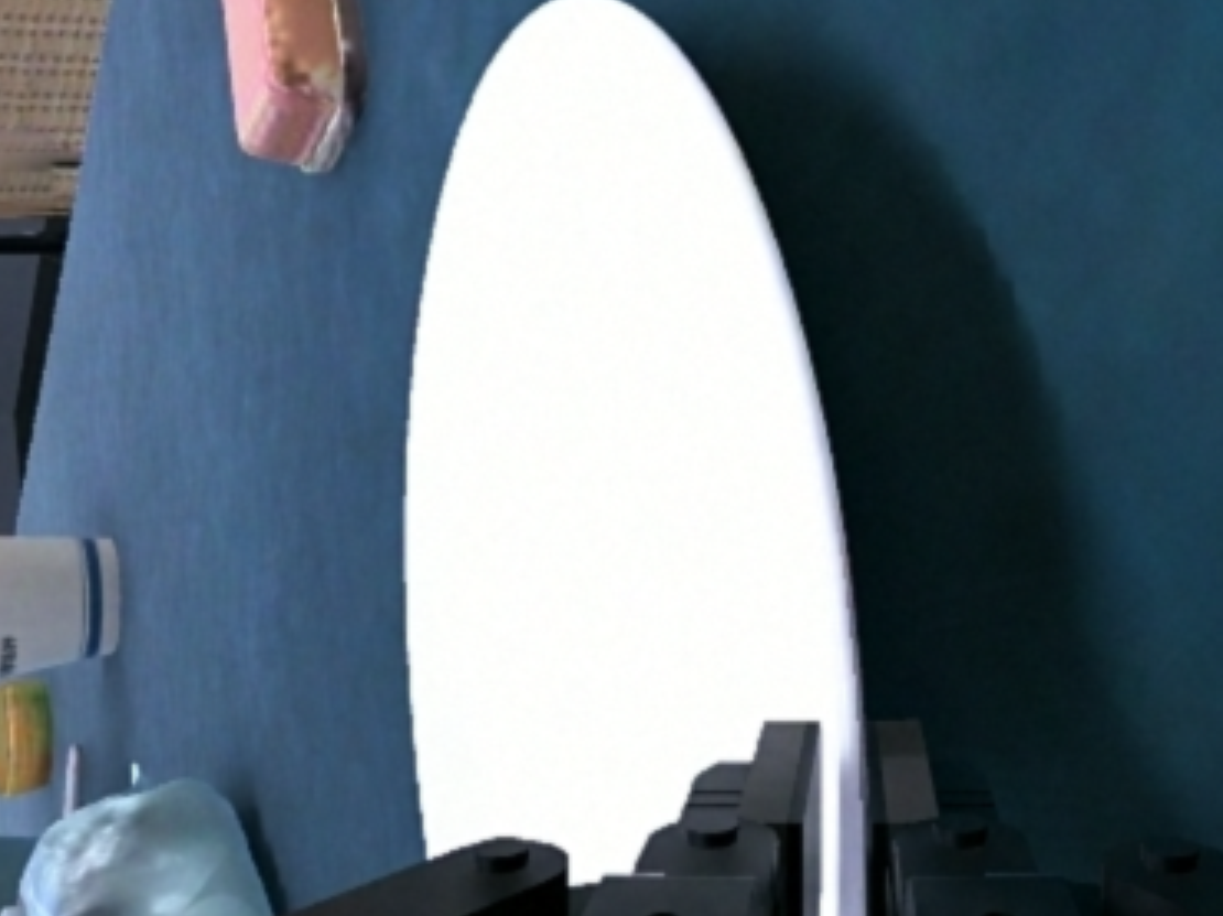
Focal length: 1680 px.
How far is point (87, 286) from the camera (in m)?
0.841
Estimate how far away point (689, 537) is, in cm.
26.0
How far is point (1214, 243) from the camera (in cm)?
18.1
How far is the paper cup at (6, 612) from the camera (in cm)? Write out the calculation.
Actual size ≈ 6.1 cm
Endpoints: (6, 535), (6, 677)
Size in pixels = 677 - 535 = 142 px
Depth = focal length · actual size / size in pixels = 1680 · 6.1 / 142 = 72.2 cm
